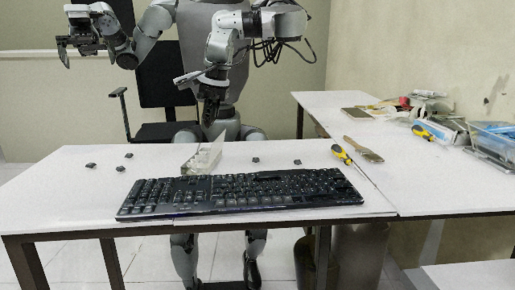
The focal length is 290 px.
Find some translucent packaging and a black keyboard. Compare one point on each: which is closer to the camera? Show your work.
Translucent packaging: at (442, 103), depth: about 92.4 cm
Black keyboard: at (309, 185), depth: about 56.7 cm
Compare the depths: 56.7 < 92.4
Closer to the camera: black keyboard
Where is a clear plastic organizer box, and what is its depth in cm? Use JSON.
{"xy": [196, 163], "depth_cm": 67.2}
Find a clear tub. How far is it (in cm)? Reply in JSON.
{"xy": [498, 144], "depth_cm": 64.9}
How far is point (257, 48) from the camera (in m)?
0.668
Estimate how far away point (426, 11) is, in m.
1.093
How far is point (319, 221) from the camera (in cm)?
55.9
